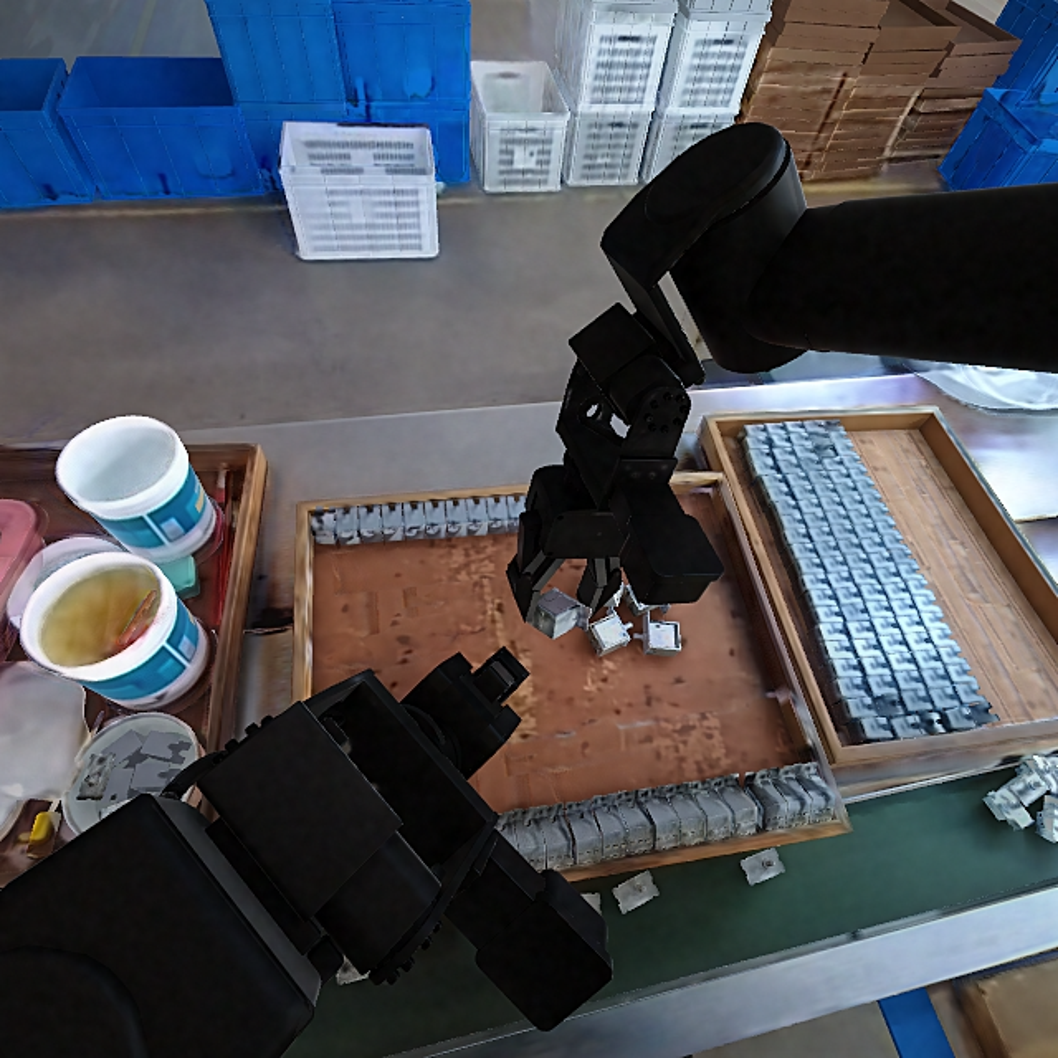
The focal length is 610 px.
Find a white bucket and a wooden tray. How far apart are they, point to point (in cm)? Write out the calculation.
White bucket: pixel (179, 523), depth ≈ 69.7 cm
Wooden tray: pixel (214, 738), depth ≈ 61.0 cm
Difference in the image plane ≈ 23.3 cm
Depth difference = 69.7 − 61.0 = 8.7 cm
Distance = √(difference in the image plane² + depth difference²) = √(23.3² + 8.7²) = 24.9 cm
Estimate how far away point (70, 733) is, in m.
0.600
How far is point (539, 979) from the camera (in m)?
0.265
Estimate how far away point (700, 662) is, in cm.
64.9
